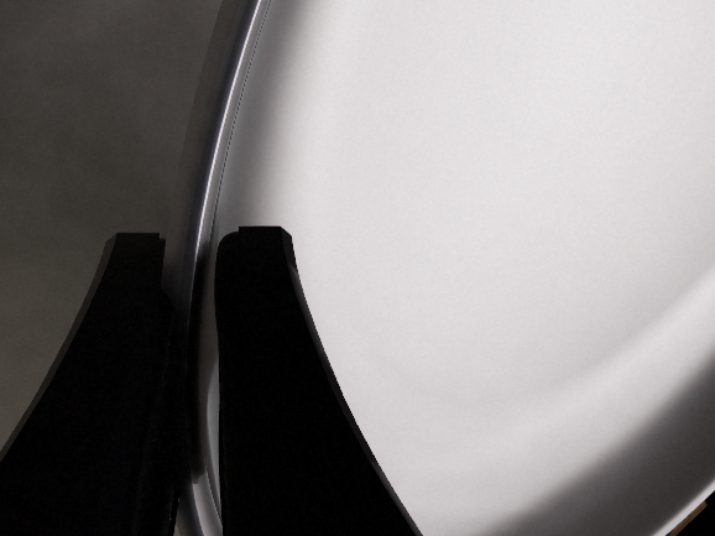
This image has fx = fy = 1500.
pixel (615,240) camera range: 22.1 cm
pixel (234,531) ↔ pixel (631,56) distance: 11.1 cm
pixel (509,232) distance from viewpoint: 19.6 cm
